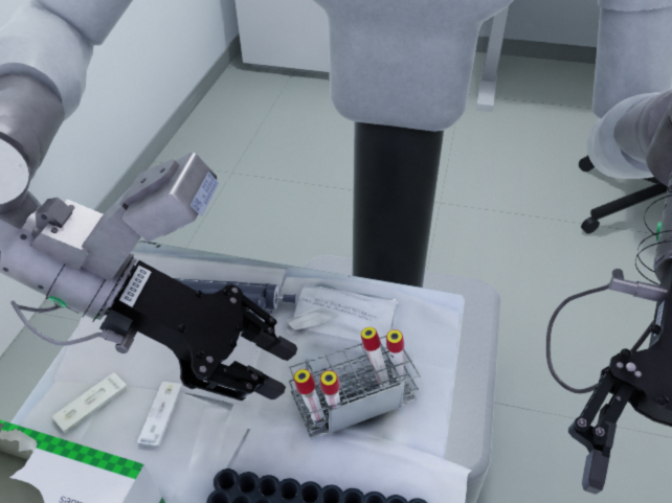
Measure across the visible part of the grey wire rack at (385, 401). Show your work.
Actual span ≈ 6.8 cm
Opposite edges: (343, 349), (368, 418)
Span in the image = √((368 − 343)² + (418 − 349)²) = 73 px
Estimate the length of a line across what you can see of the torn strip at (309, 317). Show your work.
Actual span ≈ 5.1 cm
Opposite edges: (288, 324), (333, 311)
Span in the image = √((333 − 288)² + (324 − 311)²) = 47 px
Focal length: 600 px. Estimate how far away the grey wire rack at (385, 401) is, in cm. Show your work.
Distance = focal length × actual span ÷ span in the image = 600 × 6.8 ÷ 73 = 55.9 cm
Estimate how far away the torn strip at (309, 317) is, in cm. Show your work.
Distance = focal length × actual span ÷ span in the image = 600 × 5.1 ÷ 47 = 65.1 cm
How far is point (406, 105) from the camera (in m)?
0.755
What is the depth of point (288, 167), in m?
2.178
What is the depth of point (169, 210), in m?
0.357
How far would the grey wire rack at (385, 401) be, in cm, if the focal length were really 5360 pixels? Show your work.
Distance = focal length × actual span ÷ span in the image = 5360 × 6.8 ÷ 73 = 499.3 cm
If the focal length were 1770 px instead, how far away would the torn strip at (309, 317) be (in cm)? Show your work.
Distance = focal length × actual span ÷ span in the image = 1770 × 5.1 ÷ 47 = 192.1 cm
